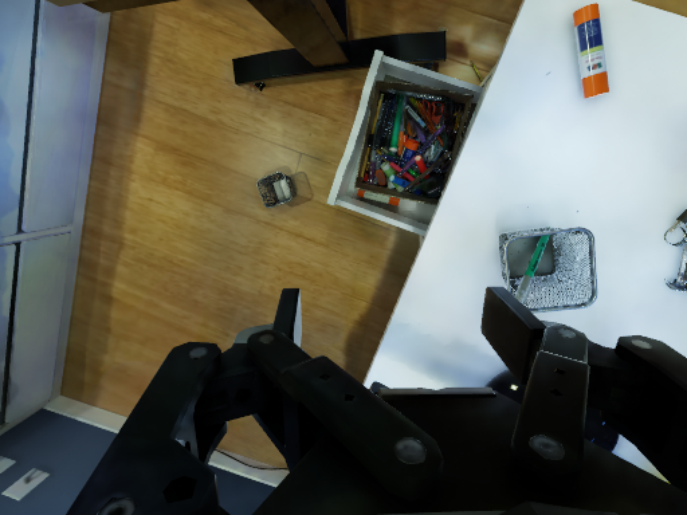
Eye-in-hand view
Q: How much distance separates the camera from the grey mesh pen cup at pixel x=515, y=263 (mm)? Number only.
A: 576
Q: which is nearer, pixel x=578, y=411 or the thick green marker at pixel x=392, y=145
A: pixel x=578, y=411
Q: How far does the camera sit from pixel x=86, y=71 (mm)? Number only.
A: 1328
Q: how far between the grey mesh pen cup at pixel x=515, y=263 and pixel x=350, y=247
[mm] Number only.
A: 833
